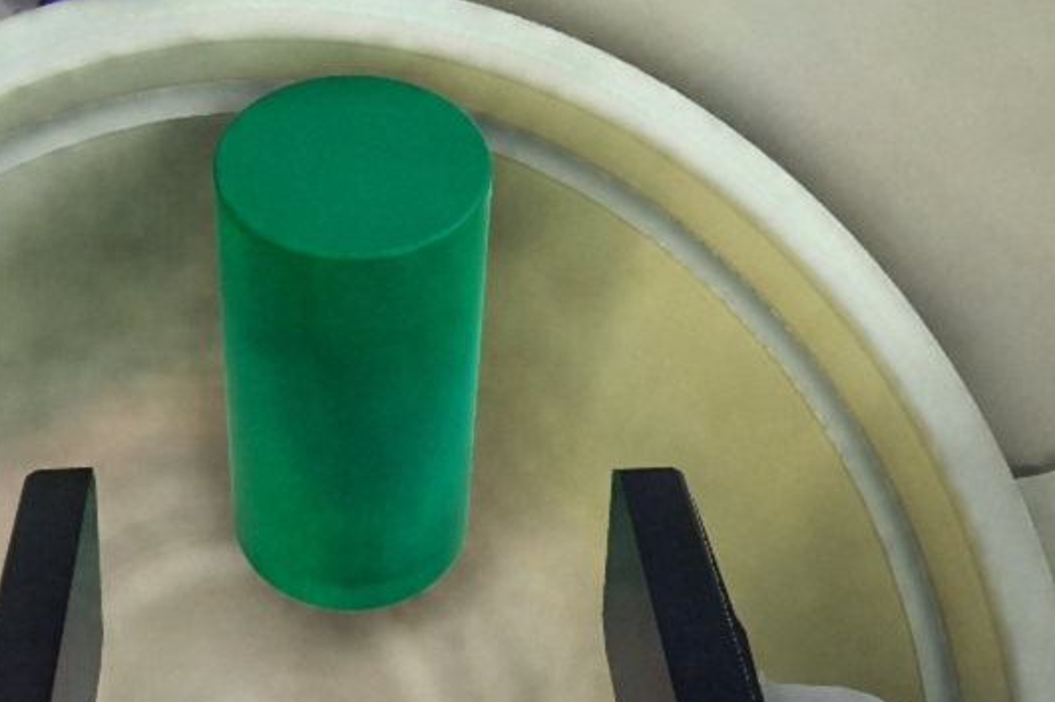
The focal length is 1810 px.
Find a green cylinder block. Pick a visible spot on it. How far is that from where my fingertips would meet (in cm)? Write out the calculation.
Where the fingertips would meet: at (356, 538), depth ≈ 17.2 cm
Green cylinder block: at (329, 430), depth ≈ 19.6 cm
Ahead = object depth − fingertip depth = 19.6 − 17.2 = 2.4 cm
Right of the fingertips ≈ -0.2 cm
Down from the fingertips ≈ -0.6 cm
Straight-line distance = √(ahead² + right² + down²) = √(2.4² + (-0.2)² + (-0.6)²) = 2.5 cm
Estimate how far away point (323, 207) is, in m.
0.184
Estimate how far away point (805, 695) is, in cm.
14.1
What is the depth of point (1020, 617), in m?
0.188
